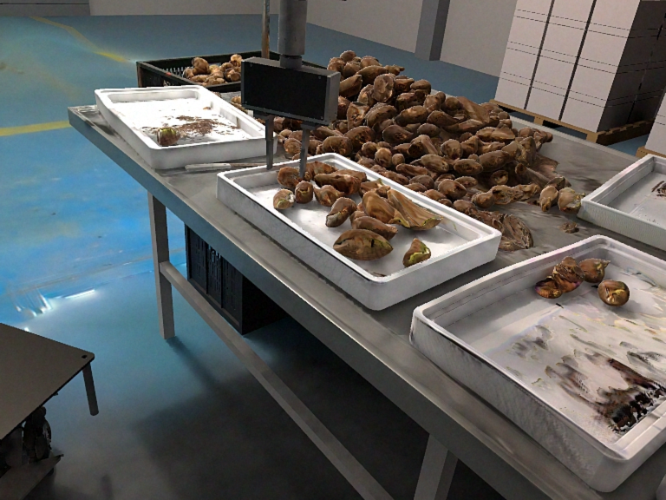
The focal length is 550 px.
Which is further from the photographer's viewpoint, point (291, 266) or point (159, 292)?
point (159, 292)

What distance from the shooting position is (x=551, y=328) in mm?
763

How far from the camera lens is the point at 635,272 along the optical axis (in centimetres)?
91.6

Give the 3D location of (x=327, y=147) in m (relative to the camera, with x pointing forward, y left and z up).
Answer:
(1.241, 0.013, 0.231)

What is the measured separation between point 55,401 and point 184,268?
0.779m

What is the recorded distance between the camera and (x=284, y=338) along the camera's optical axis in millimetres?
1932

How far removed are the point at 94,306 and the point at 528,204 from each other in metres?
1.543

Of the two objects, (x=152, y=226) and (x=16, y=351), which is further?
(x=152, y=226)

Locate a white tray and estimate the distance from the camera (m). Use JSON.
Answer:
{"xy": [129, 115], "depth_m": 1.405}

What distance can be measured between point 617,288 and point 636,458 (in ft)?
1.116

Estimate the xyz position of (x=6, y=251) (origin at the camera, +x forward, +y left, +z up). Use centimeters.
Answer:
(225.7, 133.5, -0.5)

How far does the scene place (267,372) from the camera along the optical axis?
4.394ft

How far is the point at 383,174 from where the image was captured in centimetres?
117.6

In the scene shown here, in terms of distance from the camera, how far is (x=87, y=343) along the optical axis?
182.2cm

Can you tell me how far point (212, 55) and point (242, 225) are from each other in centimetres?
133.0

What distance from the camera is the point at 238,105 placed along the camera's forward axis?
4.992 ft

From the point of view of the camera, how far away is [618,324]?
31.03 inches

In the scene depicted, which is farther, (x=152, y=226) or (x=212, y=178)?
(x=152, y=226)
